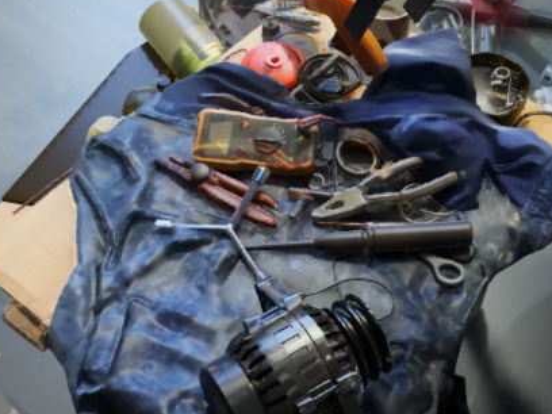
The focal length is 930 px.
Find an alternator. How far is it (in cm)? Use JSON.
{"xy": [286, 387], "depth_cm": 88.9}
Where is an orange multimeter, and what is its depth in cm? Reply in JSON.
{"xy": [294, 149], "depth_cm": 119.3}
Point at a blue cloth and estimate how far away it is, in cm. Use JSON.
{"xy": [430, 107], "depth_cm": 123.8}
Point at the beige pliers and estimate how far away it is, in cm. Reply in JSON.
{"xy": [353, 198], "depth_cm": 116.5}
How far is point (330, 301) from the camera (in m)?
1.095
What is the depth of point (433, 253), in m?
1.145
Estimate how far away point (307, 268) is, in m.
1.120
